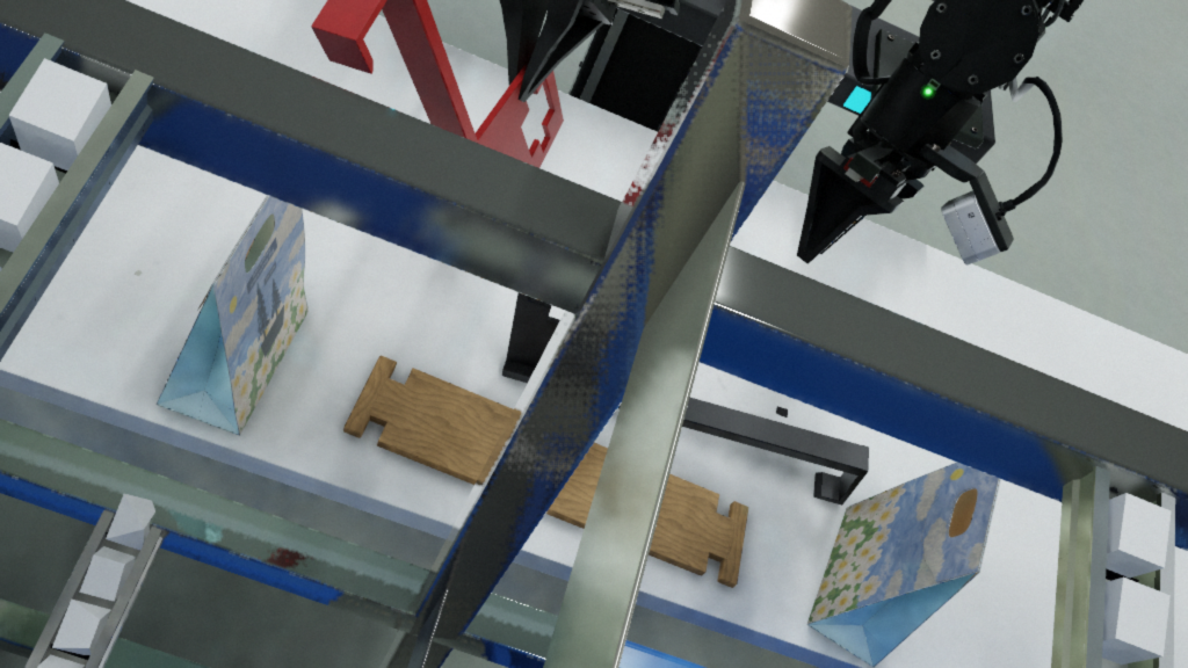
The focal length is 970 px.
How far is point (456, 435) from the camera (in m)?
0.713
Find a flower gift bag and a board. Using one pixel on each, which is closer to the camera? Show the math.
Flower gift bag: at (236, 355), depth ≈ 61.3 cm
Board: at (420, 407), depth ≈ 71.7 cm
Comparison: 61.3 < 71.7
Closer: flower gift bag
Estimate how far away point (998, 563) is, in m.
0.830
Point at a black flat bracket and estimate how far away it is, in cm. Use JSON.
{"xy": [727, 422], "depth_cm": 76.6}
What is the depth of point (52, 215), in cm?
33.6
